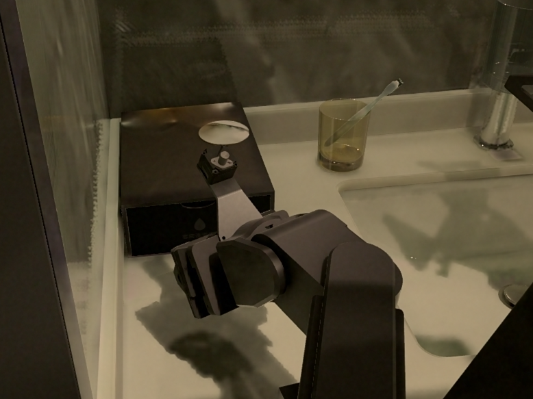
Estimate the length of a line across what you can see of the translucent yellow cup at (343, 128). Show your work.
Actual size: about 11.0 cm
Endpoints: (340, 173), (346, 98)
Size in the image = sqrt((346 - 340)^2 + (173 - 98)^2) = 75 px
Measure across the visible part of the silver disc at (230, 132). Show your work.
Actual size: about 6.9 cm
Endpoints: (198, 132), (249, 132)
Size in the image = 249 - 198 = 51 px
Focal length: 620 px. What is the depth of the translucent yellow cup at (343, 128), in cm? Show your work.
Depth = focal length * actual size / size in the image = 620 * 11.0 / 75 = 90.9 cm
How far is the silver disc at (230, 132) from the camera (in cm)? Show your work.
Depth = focal length * actual size / size in the image = 620 * 6.9 / 51 = 83.9 cm
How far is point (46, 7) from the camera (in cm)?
41.0
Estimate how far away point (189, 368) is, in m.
0.609
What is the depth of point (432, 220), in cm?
93.6
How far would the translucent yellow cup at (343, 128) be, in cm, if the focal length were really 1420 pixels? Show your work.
Depth = focal length * actual size / size in the image = 1420 * 11.0 / 75 = 208.3 cm
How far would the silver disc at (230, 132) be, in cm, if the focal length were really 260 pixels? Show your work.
Depth = focal length * actual size / size in the image = 260 * 6.9 / 51 = 35.2 cm
